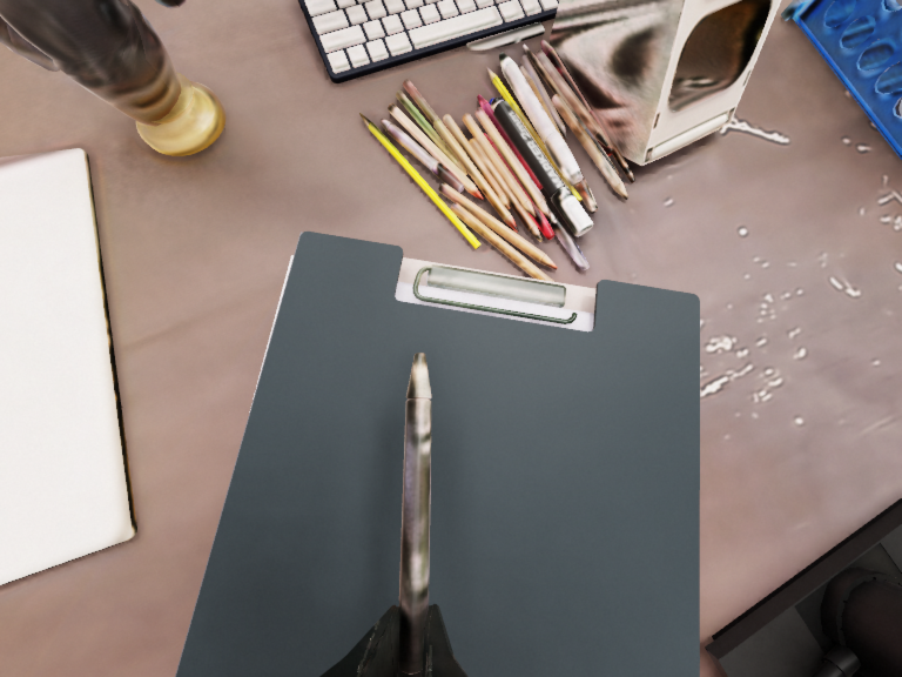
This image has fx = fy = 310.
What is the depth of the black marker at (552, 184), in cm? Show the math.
True size ≈ 14.9 cm
Opposite edges: (493, 98), (586, 232)
Size in pixels = √((586 - 493)² + (232 - 98)²) = 163 px
Distance = focal length × true size / size in pixels = 310 × 14.9 / 163 = 28.3 cm
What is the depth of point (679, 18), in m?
0.201
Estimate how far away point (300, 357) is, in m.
0.167
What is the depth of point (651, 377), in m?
0.171
